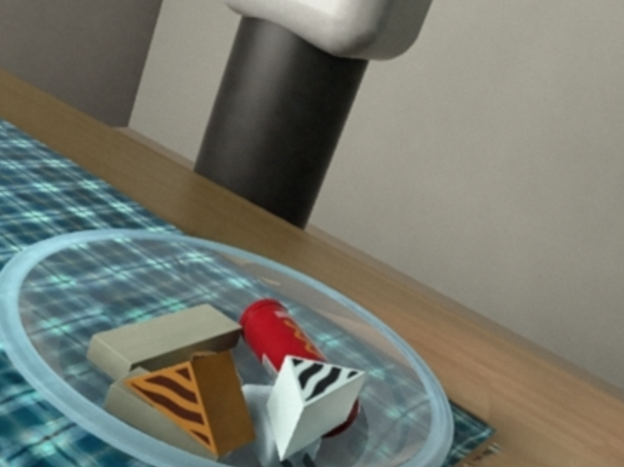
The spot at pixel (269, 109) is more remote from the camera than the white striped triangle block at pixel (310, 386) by 40.3 cm.
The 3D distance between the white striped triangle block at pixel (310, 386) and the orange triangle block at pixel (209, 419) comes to 4.5 cm.
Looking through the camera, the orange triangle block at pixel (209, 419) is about 33.7 cm away.
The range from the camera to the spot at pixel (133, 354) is 38.6 cm.
